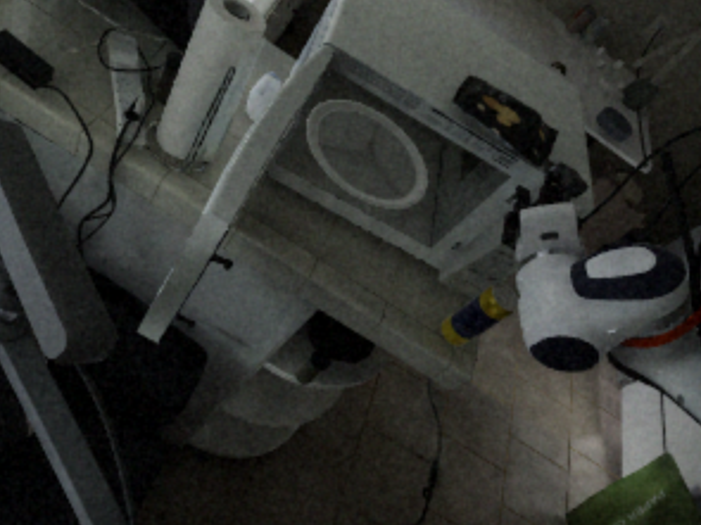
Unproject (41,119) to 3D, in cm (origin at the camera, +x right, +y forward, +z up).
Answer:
(-52.8, 98.8, 24.1)

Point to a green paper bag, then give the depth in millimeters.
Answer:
[649,514], 2129 millimeters

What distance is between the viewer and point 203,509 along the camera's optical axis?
1.663 metres

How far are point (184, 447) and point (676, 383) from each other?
1.386 metres

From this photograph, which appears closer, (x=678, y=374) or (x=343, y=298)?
(x=678, y=374)

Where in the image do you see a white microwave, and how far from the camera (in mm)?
[421, 60], 1046 mm

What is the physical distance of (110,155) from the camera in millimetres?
1001

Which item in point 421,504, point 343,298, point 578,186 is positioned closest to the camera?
point 578,186

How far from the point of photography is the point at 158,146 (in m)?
1.062

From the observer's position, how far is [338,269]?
113.1 cm

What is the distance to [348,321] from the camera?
1.131 m

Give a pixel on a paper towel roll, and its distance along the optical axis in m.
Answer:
(196, 115), 0.986 m

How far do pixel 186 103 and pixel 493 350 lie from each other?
204.0 cm

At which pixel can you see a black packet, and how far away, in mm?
[502,117], 1006 mm

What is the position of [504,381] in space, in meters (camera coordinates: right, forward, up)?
(0.630, 2.634, -0.508)

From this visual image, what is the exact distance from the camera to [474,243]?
1176 millimetres

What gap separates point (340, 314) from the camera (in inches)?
44.20

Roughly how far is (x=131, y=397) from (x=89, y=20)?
2.444 feet

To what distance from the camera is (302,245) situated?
1116 millimetres

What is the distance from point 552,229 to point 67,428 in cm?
60.8

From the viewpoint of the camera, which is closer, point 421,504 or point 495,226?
point 495,226
